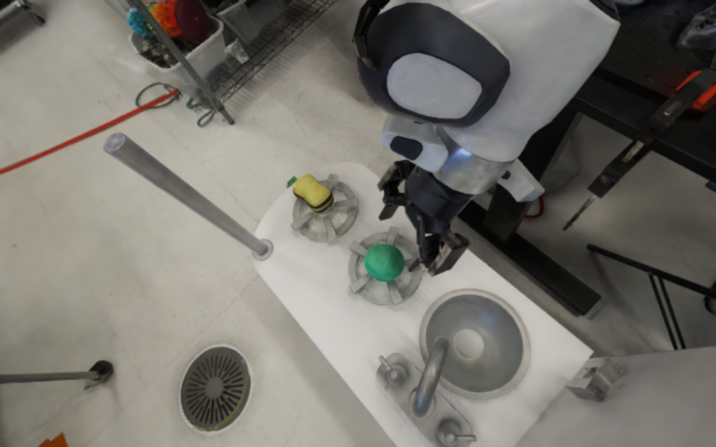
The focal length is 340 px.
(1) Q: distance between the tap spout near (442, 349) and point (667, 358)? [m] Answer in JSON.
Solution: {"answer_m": 0.209}
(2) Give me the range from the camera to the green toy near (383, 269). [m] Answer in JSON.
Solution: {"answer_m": 0.531}
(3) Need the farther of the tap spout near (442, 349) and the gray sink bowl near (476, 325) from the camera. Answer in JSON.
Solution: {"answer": "gray sink bowl"}
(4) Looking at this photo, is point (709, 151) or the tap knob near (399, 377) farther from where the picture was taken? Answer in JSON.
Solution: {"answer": "tap knob near (399, 377)"}
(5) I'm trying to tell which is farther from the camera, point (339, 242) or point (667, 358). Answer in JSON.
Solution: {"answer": "point (339, 242)"}
